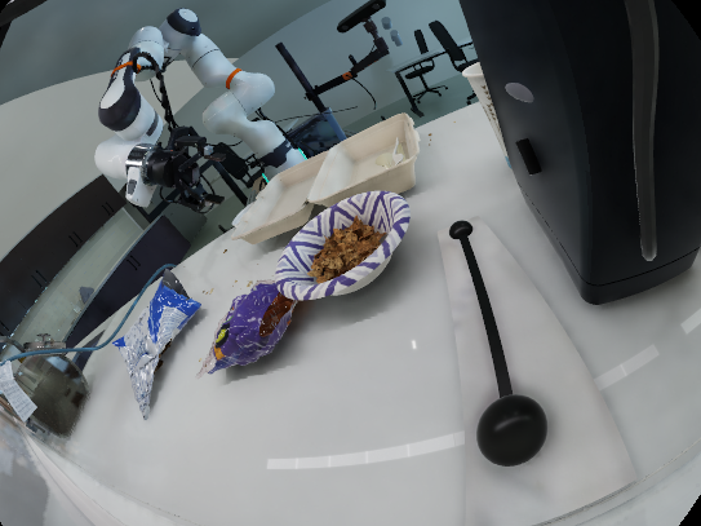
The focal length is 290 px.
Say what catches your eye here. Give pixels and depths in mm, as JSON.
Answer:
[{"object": "white rectangular slab", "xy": [579, 429], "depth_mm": 96}, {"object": "black measuring spoon", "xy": [524, 436], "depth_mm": 100}, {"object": "snacks", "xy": [345, 238], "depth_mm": 298}, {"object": "purple snack bag", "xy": [240, 334], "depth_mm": 227}, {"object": "blue silver snack bag", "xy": [150, 344], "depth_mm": 345}, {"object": "beige takeaway container", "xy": [287, 200], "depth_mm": 509}]

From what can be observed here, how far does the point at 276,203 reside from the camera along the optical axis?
1.759ft

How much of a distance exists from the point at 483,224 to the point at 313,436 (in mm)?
218

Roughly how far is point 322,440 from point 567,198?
20.5 centimetres

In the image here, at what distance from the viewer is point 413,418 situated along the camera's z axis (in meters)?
0.154

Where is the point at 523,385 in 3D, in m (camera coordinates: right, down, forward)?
(0.095, 0.066, 0.131)

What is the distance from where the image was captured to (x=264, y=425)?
7.90 inches

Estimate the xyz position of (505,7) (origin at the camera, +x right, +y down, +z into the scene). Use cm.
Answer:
(6.7, -10.9, 7.9)

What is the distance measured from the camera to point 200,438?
21.8 cm

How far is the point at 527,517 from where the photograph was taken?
80 mm

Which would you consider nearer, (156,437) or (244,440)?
(244,440)

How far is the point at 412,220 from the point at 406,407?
0.644 feet

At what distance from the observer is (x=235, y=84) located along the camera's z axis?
2.379 feet

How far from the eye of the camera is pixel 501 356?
0.487 ft

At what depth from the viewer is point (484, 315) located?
174 mm

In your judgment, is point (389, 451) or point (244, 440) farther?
point (244, 440)

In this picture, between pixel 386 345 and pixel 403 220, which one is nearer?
pixel 386 345

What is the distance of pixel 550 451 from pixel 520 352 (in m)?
0.062
